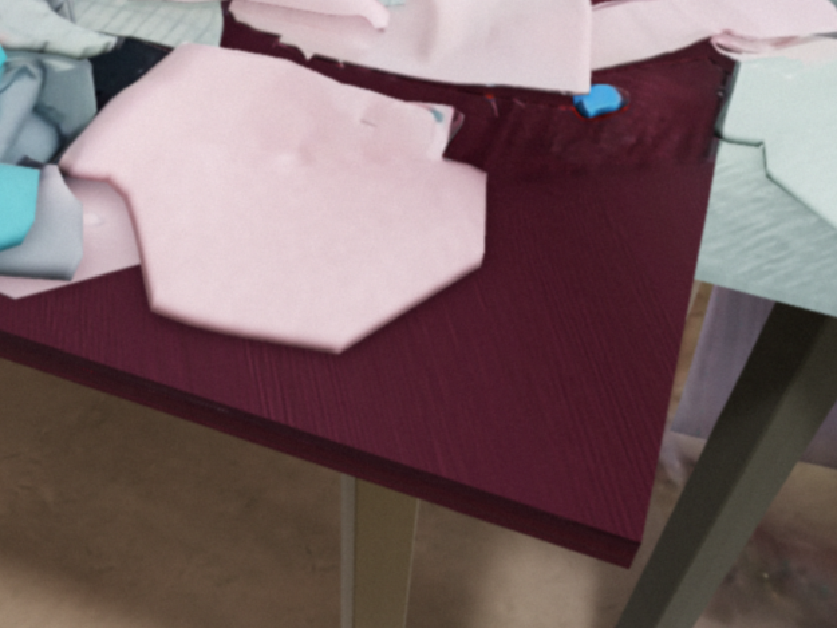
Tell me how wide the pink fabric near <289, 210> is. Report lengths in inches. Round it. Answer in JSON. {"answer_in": 10}
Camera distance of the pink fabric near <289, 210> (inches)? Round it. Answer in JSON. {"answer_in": 27}
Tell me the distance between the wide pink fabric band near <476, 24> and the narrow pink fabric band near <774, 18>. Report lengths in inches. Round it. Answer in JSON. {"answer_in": 8}
